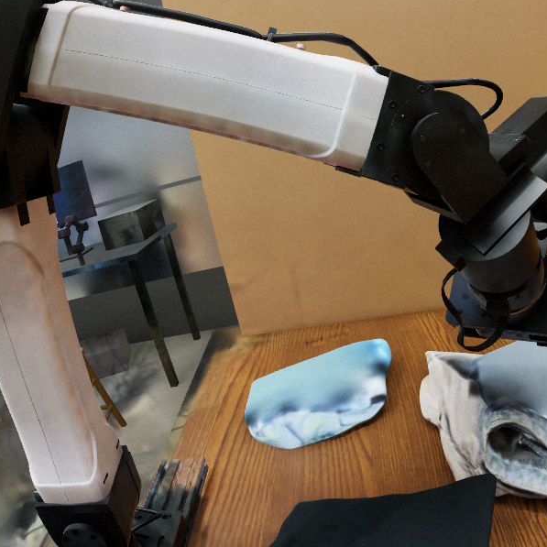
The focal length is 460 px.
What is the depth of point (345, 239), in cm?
80.4
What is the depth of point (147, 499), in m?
0.479
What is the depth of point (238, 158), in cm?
76.3
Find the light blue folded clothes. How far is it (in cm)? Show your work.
Position in the image: (277, 402)
Edge pixels: (247, 425), (387, 373)
Size in pixels = √((387 − 247)² + (425 − 373)²) = 149 px
True size ≈ 20.3 cm
Distance = focal length × true size / size in pixels = 460 × 20.3 / 149 = 62.7 cm
